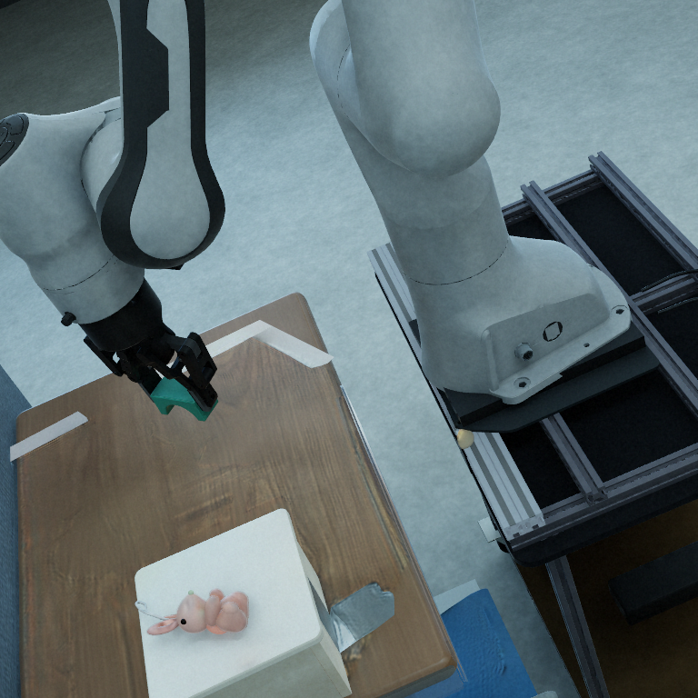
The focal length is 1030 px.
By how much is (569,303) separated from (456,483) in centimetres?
91.6

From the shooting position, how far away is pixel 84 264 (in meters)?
0.889

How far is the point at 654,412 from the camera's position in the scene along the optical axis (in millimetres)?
1041

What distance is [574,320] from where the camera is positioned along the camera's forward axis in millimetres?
1042

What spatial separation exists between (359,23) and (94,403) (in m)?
0.673

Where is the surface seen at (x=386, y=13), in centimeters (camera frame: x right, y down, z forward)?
(2.9, -25.7, 79.2)

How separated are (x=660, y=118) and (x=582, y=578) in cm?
143.1

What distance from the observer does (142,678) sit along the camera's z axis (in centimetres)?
96.9

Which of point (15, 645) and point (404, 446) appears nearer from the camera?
point (15, 645)

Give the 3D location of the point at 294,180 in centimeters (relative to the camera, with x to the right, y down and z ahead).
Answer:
(-14.9, -46.6, 285.4)

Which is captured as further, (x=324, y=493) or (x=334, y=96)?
(x=324, y=493)

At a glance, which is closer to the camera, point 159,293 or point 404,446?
point 404,446

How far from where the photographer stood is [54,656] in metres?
1.022

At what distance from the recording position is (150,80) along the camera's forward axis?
75.3 centimetres

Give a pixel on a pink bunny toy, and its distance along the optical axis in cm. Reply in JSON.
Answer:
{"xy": [234, 611], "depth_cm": 81.6}

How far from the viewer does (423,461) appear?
6.427ft

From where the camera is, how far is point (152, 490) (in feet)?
3.771

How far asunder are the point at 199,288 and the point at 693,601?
5.142 feet
